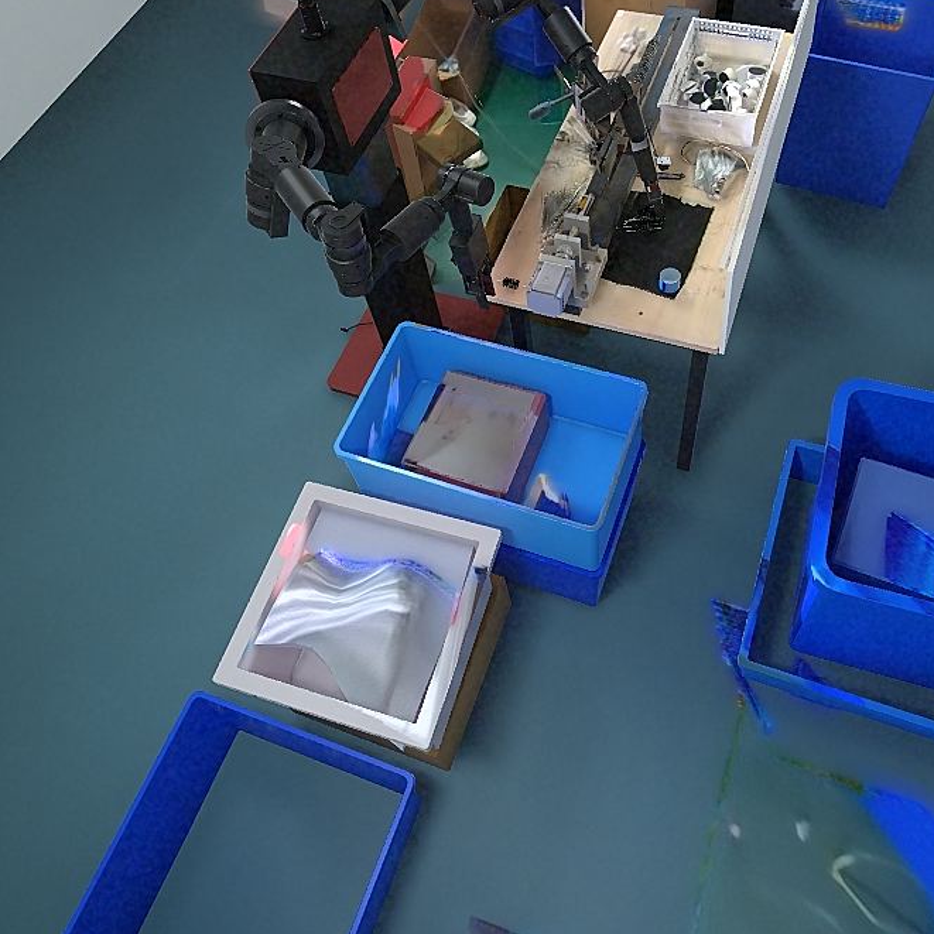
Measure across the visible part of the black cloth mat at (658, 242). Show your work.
Real size: about 22.5 cm
Edge pixels: (614, 228), (696, 255)
Size in pixels = sqrt((696 - 614)^2 + (255 - 228)^2) = 86 px
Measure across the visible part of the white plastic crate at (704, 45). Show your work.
Real size: about 27.1 cm
Edge pixels: (672, 66), (764, 93)
Size in pixels = sqrt((764 - 672)^2 + (93 - 66)^2) = 96 px
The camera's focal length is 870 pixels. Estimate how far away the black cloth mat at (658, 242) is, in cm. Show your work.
Distance = focal length * real size / size in pixels = 870 * 22.5 / 86 = 227.6 cm
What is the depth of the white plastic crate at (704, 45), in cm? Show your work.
Distance = focal length * real size / size in pixels = 870 * 27.1 / 96 = 245.6 cm
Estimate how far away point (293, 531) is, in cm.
206.4
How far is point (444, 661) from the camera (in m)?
1.867
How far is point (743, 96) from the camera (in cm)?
243.0
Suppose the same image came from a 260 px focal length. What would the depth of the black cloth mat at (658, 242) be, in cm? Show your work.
Distance = focal length * real size / size in pixels = 260 * 22.5 / 86 = 68.0 cm
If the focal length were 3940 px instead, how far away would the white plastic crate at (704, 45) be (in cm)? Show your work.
Distance = focal length * real size / size in pixels = 3940 * 27.1 / 96 = 1112.2 cm
